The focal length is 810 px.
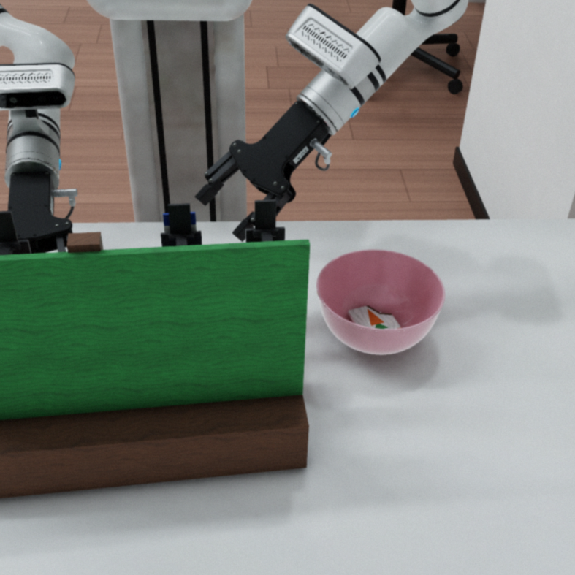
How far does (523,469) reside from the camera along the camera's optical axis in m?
0.820

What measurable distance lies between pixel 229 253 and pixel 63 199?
1969 millimetres

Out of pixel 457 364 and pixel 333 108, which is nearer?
pixel 333 108

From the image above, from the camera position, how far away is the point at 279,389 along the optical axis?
79.9cm

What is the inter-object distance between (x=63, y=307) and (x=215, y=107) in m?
0.668

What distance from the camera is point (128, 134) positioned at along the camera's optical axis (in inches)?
51.81

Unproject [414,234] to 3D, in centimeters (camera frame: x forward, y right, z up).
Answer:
(114.8, 18.1, 7.6)

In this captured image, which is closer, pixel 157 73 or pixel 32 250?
pixel 32 250

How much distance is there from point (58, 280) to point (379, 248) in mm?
541

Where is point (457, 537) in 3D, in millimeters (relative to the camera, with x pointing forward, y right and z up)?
(755, 163, -239)

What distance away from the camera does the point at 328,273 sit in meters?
0.968

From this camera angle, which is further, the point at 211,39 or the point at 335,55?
the point at 211,39

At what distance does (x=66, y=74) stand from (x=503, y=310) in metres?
0.584

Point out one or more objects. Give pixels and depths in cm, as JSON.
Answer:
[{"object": "pink bowl", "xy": [390, 289], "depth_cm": 100.4}, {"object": "rack", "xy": [181, 402], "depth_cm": 79.3}]

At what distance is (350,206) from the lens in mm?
2554

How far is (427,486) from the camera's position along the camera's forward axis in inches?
31.57

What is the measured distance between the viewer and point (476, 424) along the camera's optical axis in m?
0.868

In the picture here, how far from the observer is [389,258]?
99.1 centimetres
